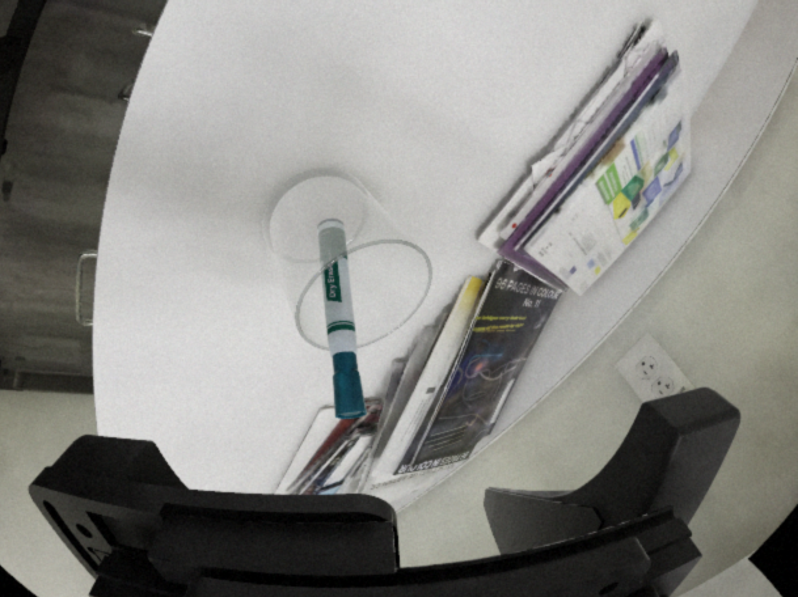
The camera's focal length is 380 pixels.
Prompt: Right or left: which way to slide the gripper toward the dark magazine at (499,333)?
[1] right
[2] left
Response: [1] right

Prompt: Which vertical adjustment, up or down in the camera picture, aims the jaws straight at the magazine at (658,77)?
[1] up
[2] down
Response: [1] up

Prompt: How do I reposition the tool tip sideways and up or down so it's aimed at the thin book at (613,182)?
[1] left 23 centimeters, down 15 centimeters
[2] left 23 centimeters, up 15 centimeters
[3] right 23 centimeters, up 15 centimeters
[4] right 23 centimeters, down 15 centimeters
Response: [3] right 23 centimeters, up 15 centimeters

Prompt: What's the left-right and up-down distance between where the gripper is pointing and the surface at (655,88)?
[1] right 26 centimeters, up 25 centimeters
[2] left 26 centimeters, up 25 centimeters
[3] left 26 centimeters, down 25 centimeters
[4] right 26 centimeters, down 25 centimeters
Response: [1] right 26 centimeters, up 25 centimeters

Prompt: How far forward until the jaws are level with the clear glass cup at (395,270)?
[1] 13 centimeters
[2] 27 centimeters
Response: [1] 13 centimeters

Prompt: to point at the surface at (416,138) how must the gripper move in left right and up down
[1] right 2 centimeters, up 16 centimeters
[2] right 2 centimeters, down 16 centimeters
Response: [1] right 2 centimeters, up 16 centimeters

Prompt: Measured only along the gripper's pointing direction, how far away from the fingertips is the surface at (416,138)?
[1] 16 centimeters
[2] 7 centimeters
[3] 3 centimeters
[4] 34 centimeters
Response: [1] 16 centimeters

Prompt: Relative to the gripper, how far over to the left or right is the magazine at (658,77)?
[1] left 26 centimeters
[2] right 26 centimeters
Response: [2] right 26 centimeters

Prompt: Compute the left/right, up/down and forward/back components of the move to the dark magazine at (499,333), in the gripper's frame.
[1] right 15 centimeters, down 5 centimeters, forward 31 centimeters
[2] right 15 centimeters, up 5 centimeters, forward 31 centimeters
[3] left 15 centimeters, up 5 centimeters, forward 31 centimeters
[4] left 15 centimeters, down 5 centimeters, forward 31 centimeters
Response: [1] right 15 centimeters, down 5 centimeters, forward 31 centimeters

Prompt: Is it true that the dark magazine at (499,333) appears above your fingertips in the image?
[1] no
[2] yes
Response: [2] yes

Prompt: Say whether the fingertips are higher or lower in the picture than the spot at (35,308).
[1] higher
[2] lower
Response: [2] lower

